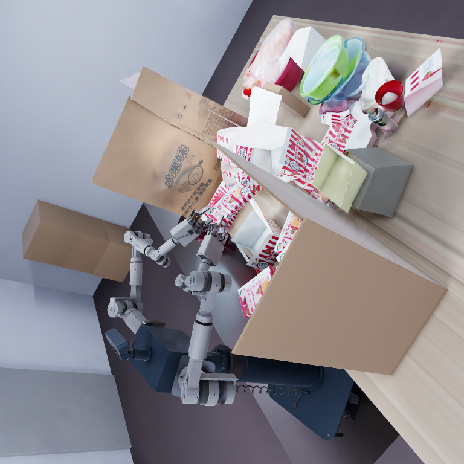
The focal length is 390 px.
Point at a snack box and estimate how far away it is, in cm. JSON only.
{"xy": [240, 190], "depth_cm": 167.7}
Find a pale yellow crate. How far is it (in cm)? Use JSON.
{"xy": [338, 179], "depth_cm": 162.8}
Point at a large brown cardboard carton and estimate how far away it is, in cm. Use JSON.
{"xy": [378, 296], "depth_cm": 114.7}
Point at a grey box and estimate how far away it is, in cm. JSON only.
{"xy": [377, 199], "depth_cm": 153.2}
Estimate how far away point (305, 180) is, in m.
1.92
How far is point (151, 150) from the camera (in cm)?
214.9
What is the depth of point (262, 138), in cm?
188.4
